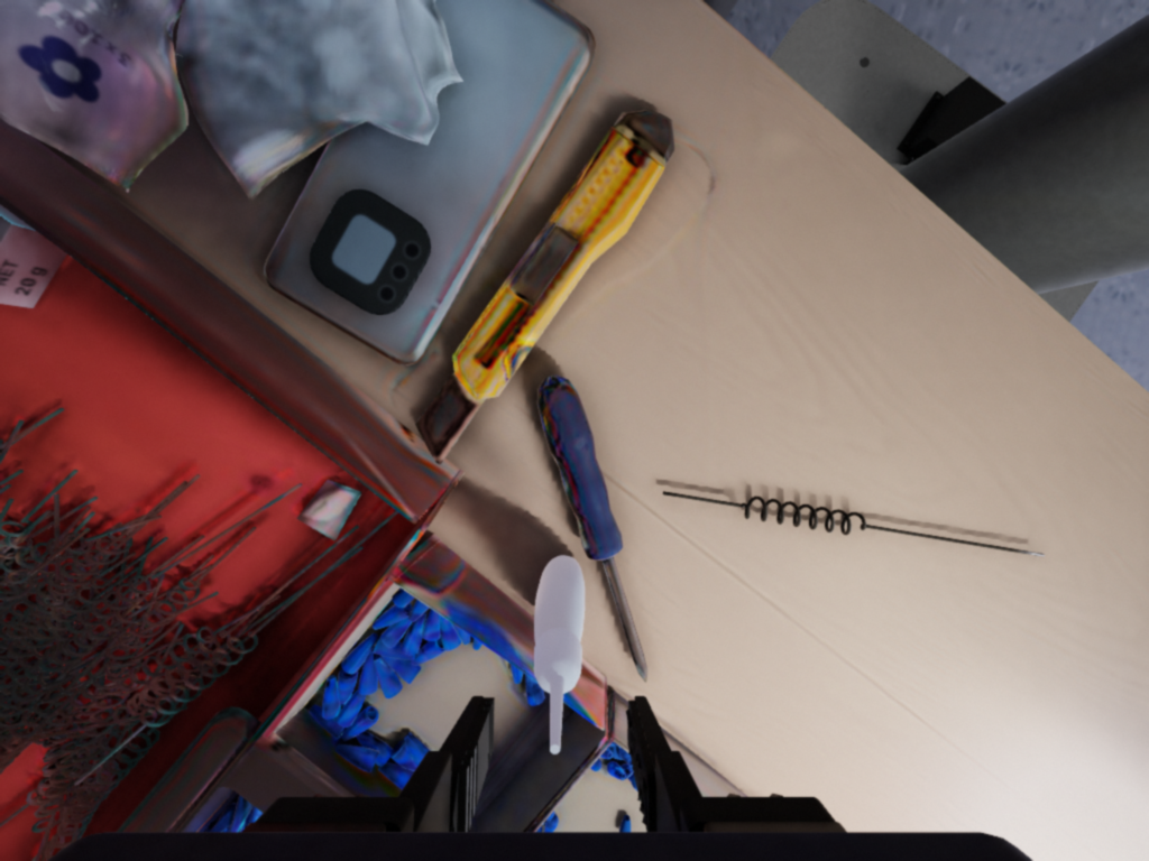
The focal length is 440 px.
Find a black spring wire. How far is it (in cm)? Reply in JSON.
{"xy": [796, 516], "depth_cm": 21.3}
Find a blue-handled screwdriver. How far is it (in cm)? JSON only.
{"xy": [593, 508], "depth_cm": 19.5}
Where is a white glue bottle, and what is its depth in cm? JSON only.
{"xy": [567, 601], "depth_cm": 17.8}
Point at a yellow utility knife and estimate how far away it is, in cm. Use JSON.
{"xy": [504, 348], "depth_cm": 19.6}
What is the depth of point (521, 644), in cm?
19.9
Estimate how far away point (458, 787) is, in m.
0.10
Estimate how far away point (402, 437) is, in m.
0.20
